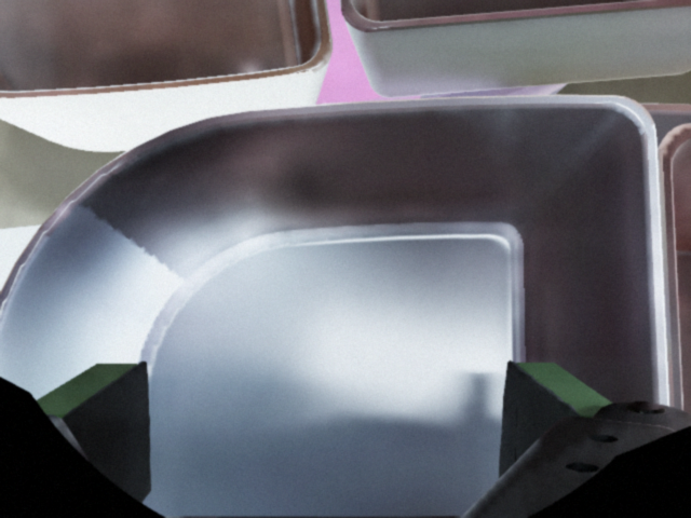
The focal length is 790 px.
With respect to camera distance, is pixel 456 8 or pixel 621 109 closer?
pixel 621 109

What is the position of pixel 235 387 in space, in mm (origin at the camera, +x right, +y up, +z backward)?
(-23, -28, -168)

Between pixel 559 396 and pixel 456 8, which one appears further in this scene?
pixel 456 8

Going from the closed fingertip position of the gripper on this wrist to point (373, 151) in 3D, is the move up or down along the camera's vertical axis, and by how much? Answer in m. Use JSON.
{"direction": "up", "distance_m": 0.048}

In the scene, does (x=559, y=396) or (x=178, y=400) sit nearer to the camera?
(x=559, y=396)

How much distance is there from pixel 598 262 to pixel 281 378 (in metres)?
0.07

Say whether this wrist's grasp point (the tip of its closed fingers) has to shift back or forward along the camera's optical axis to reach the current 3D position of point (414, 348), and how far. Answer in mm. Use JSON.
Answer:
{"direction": "forward", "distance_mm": 26}

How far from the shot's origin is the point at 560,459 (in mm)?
61

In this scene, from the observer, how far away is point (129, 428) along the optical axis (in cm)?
12.5

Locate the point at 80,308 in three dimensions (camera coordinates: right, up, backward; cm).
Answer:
(-4.6, -0.9, -13.7)

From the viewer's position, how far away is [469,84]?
0.20m

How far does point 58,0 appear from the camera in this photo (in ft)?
0.70

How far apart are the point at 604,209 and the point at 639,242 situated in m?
0.01

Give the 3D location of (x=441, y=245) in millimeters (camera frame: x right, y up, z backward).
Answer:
(21, 3, -173)

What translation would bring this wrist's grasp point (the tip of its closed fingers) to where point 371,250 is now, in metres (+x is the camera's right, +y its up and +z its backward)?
(0.009, 0.031, -0.029)

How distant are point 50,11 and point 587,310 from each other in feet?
0.54

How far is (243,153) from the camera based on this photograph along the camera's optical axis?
13.1 cm

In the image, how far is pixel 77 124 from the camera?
173 millimetres

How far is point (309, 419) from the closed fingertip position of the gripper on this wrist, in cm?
2.4

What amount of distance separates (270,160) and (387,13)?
0.09 metres

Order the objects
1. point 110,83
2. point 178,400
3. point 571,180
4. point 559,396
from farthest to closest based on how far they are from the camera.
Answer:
1. point 110,83
2. point 178,400
3. point 571,180
4. point 559,396

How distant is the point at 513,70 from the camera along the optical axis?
18.9 cm

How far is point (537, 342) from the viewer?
0.16 m

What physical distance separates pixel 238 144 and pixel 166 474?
77 mm

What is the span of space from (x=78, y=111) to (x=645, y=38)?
12.2 centimetres

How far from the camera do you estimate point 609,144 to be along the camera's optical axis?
0.423 ft

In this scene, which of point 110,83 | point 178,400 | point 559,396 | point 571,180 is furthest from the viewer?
point 110,83
